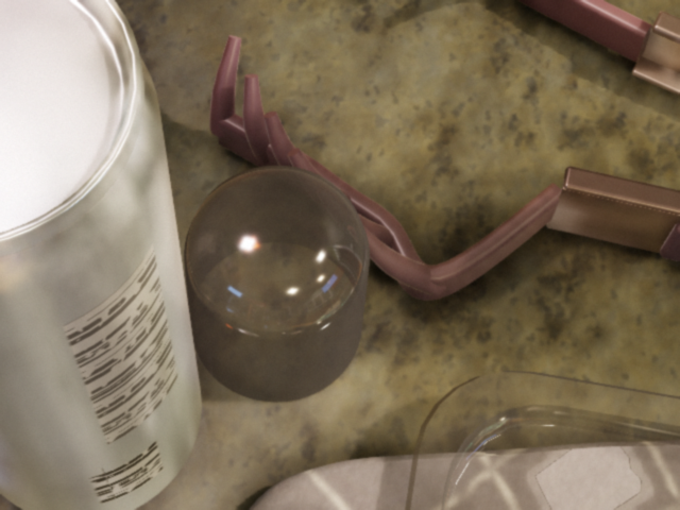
The camera sees the point at x=366, y=390 at a depth of 34 cm.
The camera sees the point at x=658, y=366 at a depth of 35 cm.
The camera sees the point at x=34, y=116 at a depth of 20 cm.
The camera sees the point at x=422, y=122 at a depth of 37 cm.
The camera sees the point at x=516, y=218 at a depth of 34 cm.
